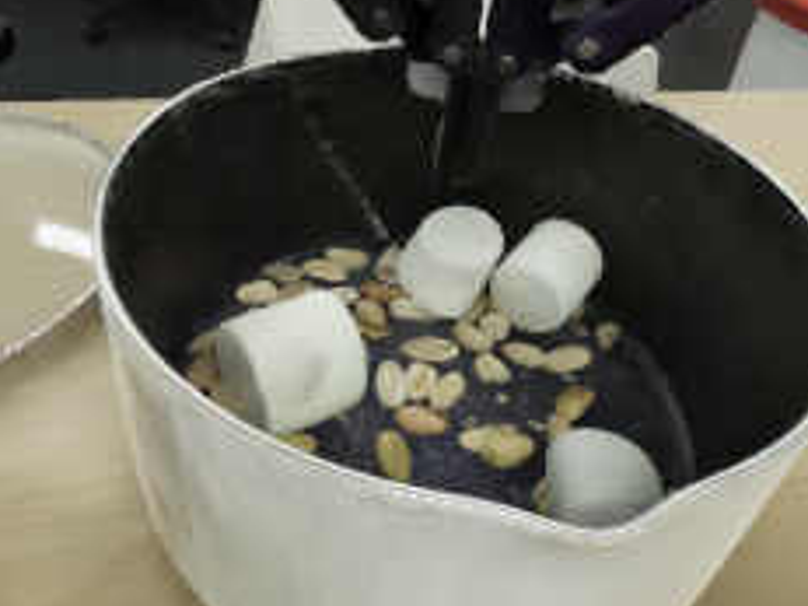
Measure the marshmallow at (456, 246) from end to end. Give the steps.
Actual size ≈ 3.8 cm
Endpoints: (422, 304), (478, 210)
Size in the image = √((478 − 422)² + (304 − 210)²) = 109 px
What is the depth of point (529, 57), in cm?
17.4
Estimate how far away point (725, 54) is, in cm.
166.6
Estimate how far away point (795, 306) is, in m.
0.166
